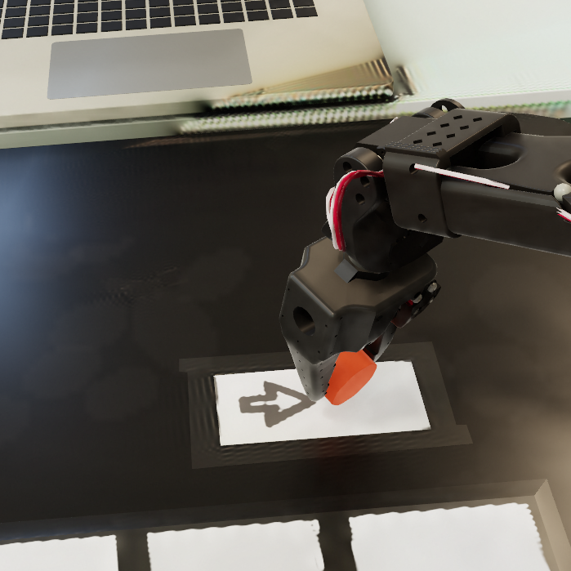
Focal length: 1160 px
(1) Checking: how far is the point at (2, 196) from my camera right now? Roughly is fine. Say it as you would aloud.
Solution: Seventy-nine centimetres
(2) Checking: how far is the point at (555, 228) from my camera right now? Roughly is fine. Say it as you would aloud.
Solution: Forty centimetres
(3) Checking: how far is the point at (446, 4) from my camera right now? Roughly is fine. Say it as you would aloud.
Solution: Ninety-seven centimetres
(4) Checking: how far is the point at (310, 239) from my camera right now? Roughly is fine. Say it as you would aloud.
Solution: Seventy-four centimetres
